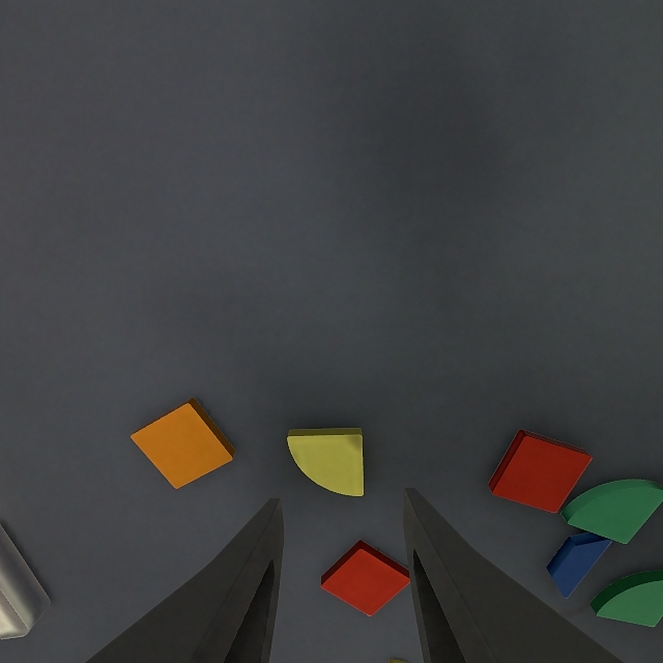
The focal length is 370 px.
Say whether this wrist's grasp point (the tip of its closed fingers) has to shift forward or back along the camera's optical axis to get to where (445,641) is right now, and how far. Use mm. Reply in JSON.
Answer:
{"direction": "back", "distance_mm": 27}

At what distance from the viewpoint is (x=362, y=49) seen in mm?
93

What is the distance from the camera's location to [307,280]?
0.364 ft

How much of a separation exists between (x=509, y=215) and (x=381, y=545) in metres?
0.123

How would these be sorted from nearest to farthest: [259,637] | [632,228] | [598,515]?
[259,637] → [632,228] → [598,515]

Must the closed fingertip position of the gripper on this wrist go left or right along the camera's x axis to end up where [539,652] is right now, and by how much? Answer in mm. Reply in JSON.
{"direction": "right", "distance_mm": 22}

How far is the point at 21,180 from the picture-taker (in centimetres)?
10.4

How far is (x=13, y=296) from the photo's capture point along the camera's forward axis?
114 millimetres

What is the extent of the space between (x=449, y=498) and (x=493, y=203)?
100mm

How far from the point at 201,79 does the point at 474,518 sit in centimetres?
16.3

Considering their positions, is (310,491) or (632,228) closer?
(632,228)

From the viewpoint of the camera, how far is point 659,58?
92 mm

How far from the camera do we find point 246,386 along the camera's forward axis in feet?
0.400

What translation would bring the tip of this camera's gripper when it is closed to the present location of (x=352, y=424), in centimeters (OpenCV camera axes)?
(0.4, -1.9, 2.0)

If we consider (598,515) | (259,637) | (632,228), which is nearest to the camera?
(259,637)

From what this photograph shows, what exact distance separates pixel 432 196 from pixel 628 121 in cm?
5.2

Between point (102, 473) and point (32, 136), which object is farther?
point (102, 473)

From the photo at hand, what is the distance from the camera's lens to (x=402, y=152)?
0.100 meters

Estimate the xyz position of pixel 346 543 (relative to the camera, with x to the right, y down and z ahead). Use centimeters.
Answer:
(0.6, 8.0, 14.1)

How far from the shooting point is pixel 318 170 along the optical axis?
102 mm

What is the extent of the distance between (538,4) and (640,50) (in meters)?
0.028

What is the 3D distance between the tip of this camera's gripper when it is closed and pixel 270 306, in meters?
0.062

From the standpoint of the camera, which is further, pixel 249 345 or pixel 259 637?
pixel 249 345

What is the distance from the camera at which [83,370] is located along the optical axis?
12.1 centimetres

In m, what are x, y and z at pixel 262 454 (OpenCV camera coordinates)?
(-0.024, 0.043, 0.130)

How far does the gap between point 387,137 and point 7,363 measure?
0.447 feet

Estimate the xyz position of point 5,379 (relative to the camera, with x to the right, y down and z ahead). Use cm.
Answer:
(-10.7, 1.6, 12.3)
